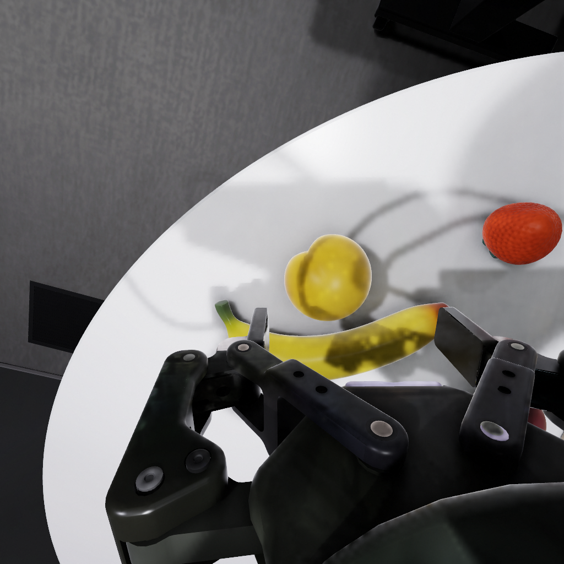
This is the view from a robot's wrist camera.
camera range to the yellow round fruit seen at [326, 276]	19.5 cm
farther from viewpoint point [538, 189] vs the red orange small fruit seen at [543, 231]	point [538, 189]
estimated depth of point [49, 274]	104.6 cm
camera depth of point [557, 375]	10.5 cm
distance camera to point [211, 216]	23.4 cm
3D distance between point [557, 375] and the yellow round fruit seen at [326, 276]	11.7 cm
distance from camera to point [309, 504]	6.1 cm
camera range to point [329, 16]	79.9 cm
